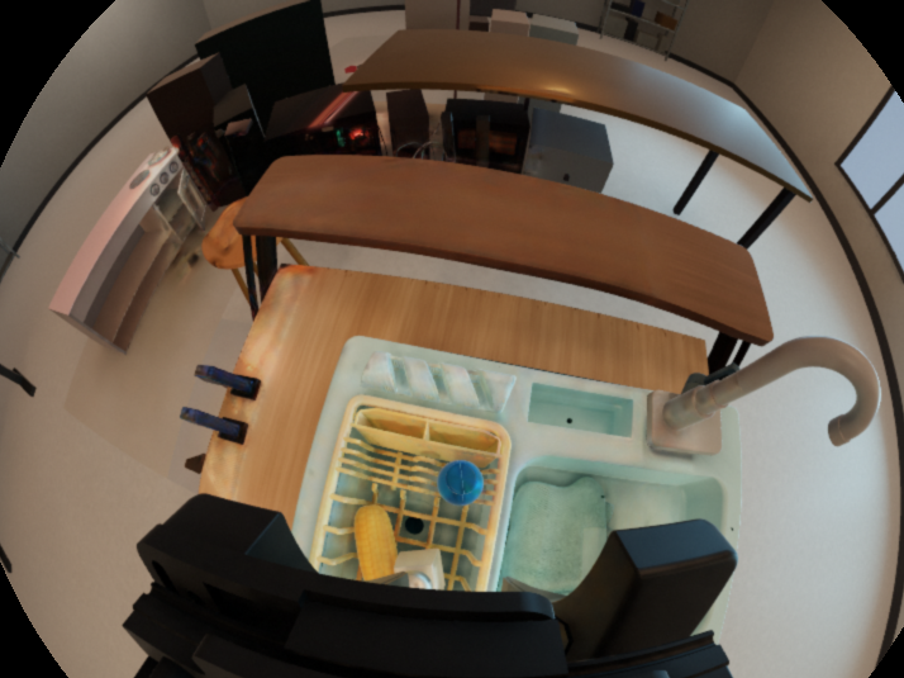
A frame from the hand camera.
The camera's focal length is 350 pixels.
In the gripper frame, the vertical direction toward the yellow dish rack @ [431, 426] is up.
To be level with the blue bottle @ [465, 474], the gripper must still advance 0.057m.
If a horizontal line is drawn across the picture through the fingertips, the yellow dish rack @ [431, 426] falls above it.
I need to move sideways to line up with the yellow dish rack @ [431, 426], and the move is 0.025m to the left.
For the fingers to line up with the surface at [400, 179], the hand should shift 0.075m to the left.
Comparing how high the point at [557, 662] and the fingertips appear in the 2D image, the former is lower.
